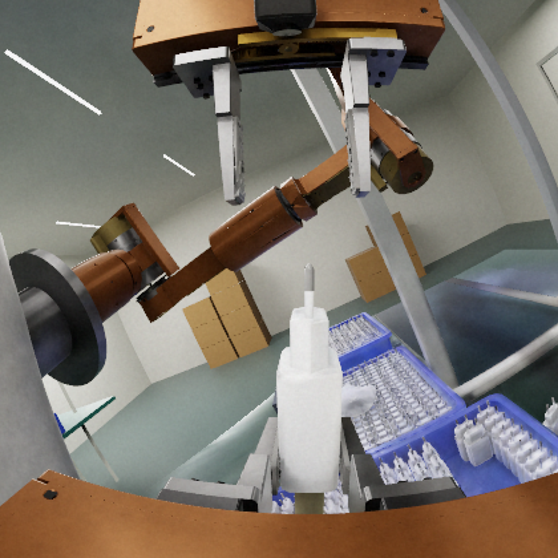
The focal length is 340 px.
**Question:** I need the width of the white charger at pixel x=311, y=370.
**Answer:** 0.024 meters

